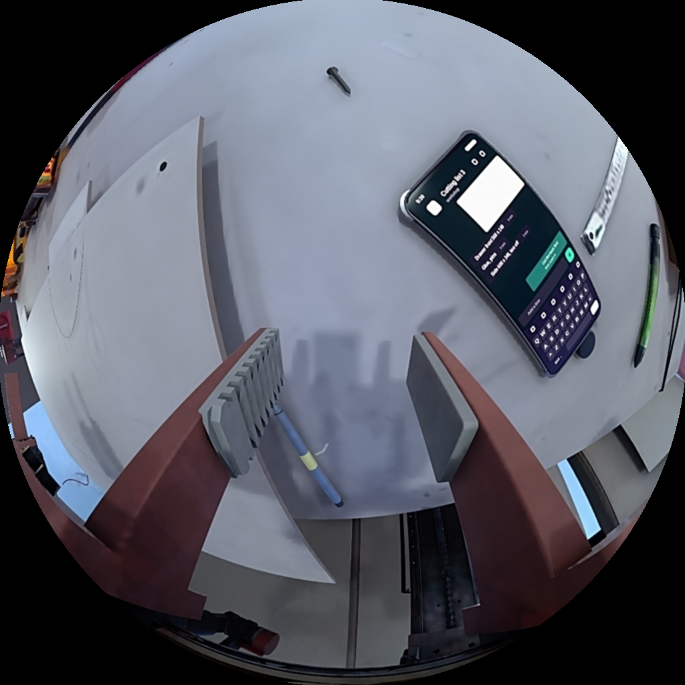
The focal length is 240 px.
1. What's the camera-distance offset of the large light grey board at pixel (x=119, y=334) beyond the black smartphone at pixel (x=451, y=206)?
About 0.024 meters
2. What's the camera depth reading for the white ruler at pixel (x=590, y=241)?
About 0.093 meters
3. How far does the spot at (x=441, y=536) lie from the point of view of this shot?
About 0.344 meters
4. Tell me the distance between the camera and the spot at (x=126, y=225).
About 0.102 meters
5. How far away does the spot at (x=558, y=244) sit from the point where this was shot?
About 0.095 meters
6. Along the viewing direction, how far away is the spot at (x=168, y=173)?
About 0.090 meters
7. How far off is the spot at (x=415, y=514) from whoever took this picture?
About 0.428 meters
8. What distance is the spot at (x=578, y=273) from the camera at?
About 0.097 meters
